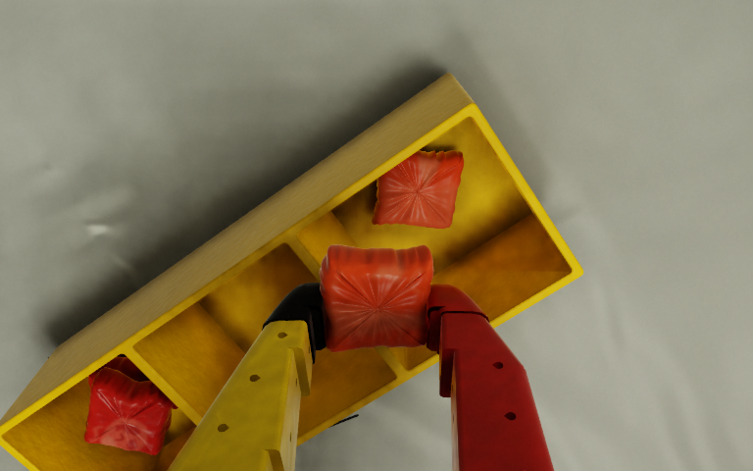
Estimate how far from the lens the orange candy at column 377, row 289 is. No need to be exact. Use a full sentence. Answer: Along the camera's viewing axis, the orange candy at column 377, row 289 is 0.12 metres out.
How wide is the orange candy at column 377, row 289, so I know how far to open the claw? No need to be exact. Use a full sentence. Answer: The width across the orange candy at column 377, row 289 works out to 0.02 metres.
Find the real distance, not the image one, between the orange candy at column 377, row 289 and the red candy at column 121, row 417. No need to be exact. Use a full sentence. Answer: The distance of the orange candy at column 377, row 289 from the red candy at column 121, row 417 is about 0.09 metres.
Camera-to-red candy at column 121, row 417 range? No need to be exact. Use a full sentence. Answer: From the lens, the red candy at column 121, row 417 is about 0.17 metres away.
